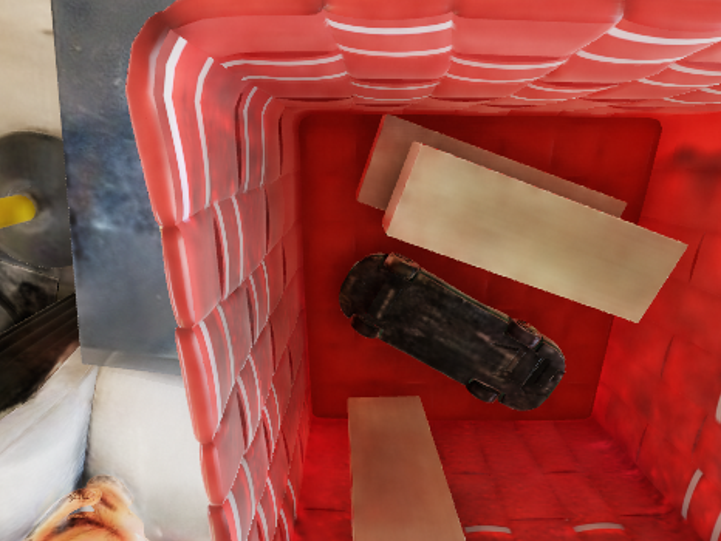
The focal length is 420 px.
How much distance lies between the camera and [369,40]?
5.6cm

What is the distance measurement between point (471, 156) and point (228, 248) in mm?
76

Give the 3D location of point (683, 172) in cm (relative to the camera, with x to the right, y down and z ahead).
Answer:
(9.4, -2.9, 12.7)

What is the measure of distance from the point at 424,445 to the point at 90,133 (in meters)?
0.714

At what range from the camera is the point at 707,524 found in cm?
11.8

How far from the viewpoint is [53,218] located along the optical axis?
1.016 meters

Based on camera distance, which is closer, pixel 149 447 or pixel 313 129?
pixel 313 129

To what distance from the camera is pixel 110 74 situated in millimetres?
608

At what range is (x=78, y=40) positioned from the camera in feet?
1.944

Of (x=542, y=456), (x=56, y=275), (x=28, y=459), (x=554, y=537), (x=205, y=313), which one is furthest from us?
(x=56, y=275)

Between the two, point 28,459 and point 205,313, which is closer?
point 205,313

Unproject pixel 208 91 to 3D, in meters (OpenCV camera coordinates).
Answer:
(-0.023, -0.027, 0.064)

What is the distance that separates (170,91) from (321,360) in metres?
0.117

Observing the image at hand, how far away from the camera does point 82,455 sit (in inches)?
34.57

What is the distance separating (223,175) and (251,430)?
51 mm

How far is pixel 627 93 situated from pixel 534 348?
3.00 inches

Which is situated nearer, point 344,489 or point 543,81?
point 543,81

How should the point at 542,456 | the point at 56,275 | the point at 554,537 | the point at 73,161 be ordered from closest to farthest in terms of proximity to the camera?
the point at 554,537 < the point at 542,456 < the point at 73,161 < the point at 56,275

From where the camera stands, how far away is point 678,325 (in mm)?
127

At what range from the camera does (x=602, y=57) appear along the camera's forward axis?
0.062 m

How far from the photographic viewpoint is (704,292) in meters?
0.119

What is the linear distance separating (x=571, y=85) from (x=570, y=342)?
0.350 feet

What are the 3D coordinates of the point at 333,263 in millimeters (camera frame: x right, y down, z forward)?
(-10, -2, 145)
